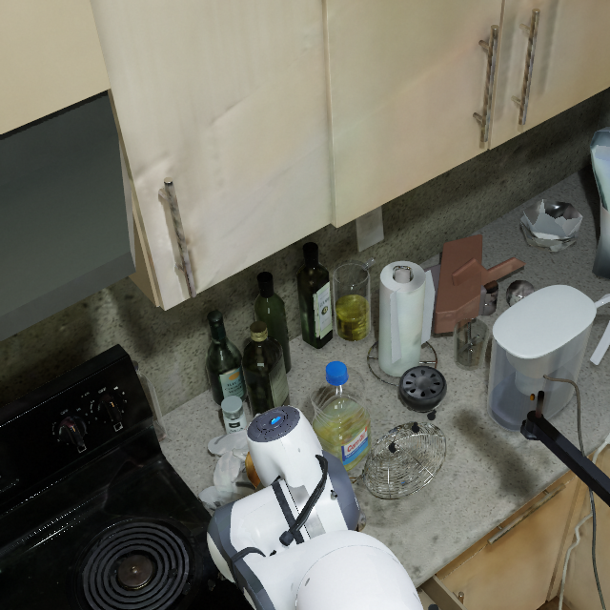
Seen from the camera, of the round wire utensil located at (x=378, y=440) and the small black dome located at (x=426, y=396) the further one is the small black dome.
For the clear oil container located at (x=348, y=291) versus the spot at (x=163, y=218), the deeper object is the clear oil container located at (x=348, y=291).
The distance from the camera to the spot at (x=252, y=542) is 1.04m.
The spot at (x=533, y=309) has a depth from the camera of 1.75m.
